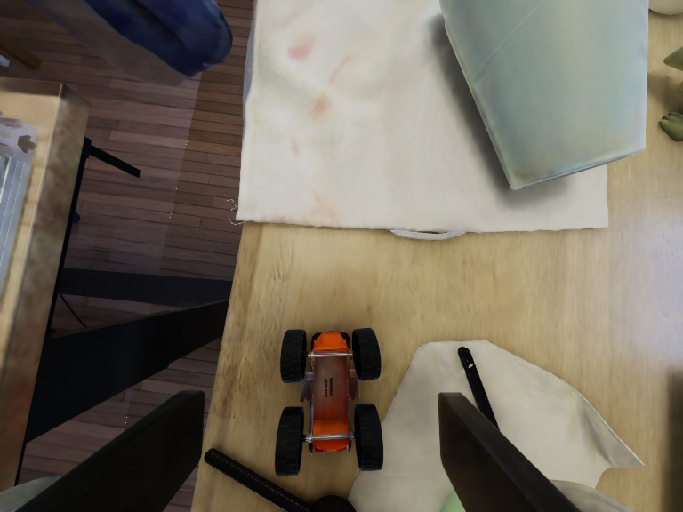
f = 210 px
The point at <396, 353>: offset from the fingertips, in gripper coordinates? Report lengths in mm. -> Right by 46 mm, then down by 10 mm, then forward by 80 mm
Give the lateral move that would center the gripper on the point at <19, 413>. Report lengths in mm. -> Left by 306 mm
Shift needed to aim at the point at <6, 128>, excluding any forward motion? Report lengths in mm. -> Left by 296 mm, then up by 178 mm
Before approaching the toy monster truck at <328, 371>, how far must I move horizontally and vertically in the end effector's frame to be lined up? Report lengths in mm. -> Left by 1 mm, then down by 15 mm
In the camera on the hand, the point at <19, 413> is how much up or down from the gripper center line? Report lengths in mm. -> Down by 89 mm
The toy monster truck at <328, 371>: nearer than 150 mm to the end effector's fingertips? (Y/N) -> Y
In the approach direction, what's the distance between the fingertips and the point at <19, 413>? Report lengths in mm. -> 141 mm
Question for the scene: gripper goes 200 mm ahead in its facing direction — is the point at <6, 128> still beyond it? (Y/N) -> N
